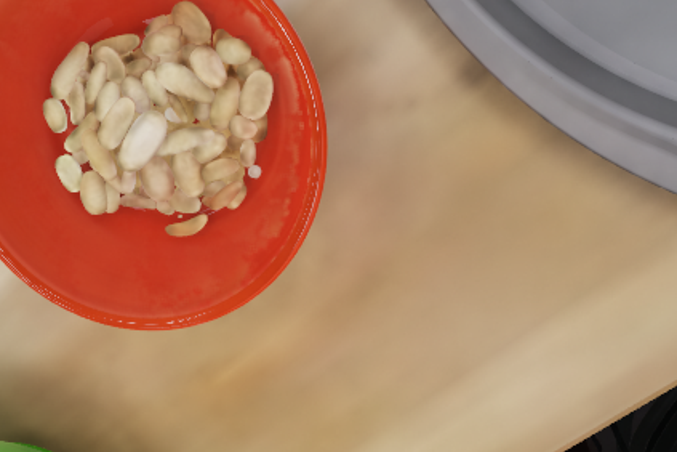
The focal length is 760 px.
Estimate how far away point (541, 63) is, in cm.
21.8
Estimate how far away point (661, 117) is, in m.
0.219
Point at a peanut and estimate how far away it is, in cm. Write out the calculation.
Location: (76, 60)
Edge pixels: (55, 97), (81, 41)
Apparent span = sqrt((81 - 55)**2 + (97 - 41)**2) = 62 px
Actual span ~ 1.9 cm
Depth = focal length * actual span / apparent span = 760 * 1.9 / 62 = 23.3 cm
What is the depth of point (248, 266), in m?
0.225
